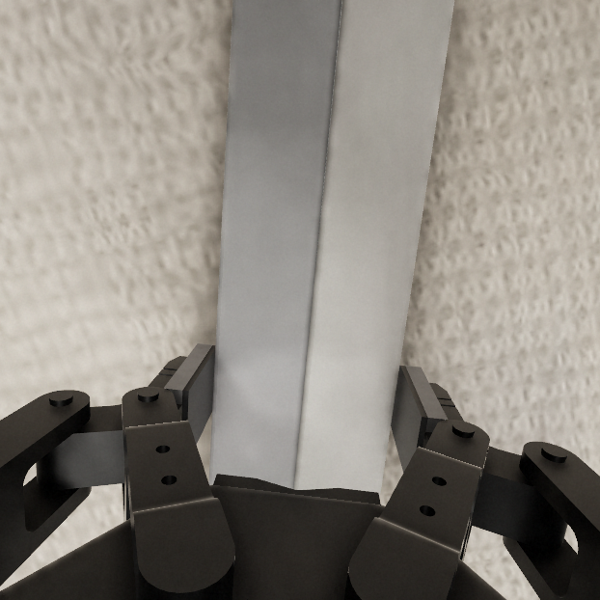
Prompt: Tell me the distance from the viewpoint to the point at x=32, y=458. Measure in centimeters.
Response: 9 cm.

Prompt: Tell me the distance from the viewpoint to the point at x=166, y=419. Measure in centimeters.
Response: 10 cm.

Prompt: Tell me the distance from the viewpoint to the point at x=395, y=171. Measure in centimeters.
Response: 13 cm.

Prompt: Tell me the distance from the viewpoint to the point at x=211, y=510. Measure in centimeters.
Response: 7 cm.

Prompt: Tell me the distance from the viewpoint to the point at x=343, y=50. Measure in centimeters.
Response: 12 cm.

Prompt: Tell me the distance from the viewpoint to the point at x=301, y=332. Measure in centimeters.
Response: 14 cm.

